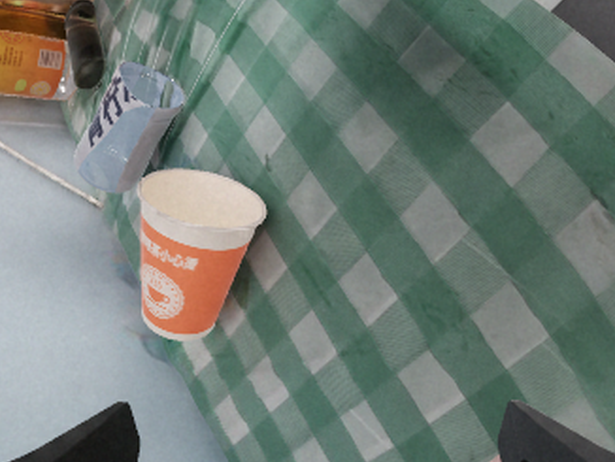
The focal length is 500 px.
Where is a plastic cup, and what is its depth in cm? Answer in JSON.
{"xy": [131, 149], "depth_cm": 40.8}
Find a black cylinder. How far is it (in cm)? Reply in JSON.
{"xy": [91, 57], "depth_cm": 49.6}
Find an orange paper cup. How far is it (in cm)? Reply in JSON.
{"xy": [187, 295], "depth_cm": 34.1}
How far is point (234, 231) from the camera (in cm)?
31.4
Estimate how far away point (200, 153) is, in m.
0.410
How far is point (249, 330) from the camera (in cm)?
38.6
